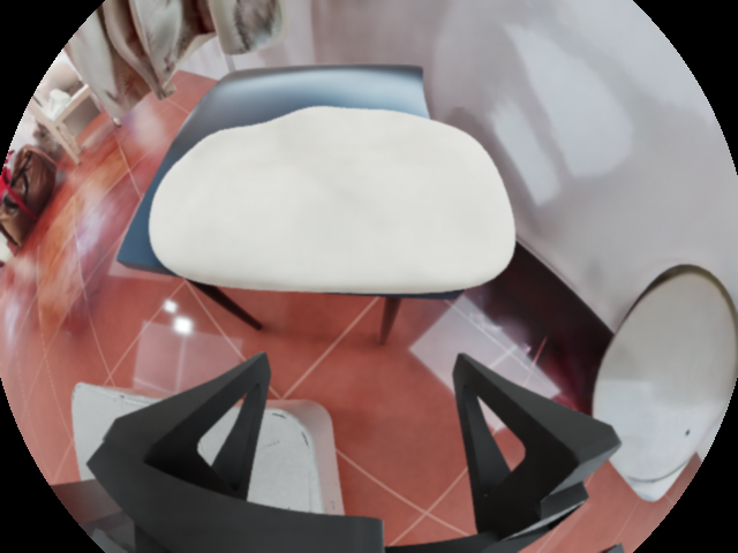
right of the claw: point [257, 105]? No
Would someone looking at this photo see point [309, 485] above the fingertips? No
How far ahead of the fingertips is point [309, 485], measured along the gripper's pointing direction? Approx. 2.4cm
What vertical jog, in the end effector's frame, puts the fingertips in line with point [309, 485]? 22.9cm down
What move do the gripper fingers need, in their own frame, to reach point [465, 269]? 6.8cm right, then 1.9cm up, then 6.7cm forward
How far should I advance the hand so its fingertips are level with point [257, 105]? Approx. 31.4cm
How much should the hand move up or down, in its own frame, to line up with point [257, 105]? 19.0cm up
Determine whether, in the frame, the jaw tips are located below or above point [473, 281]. Below
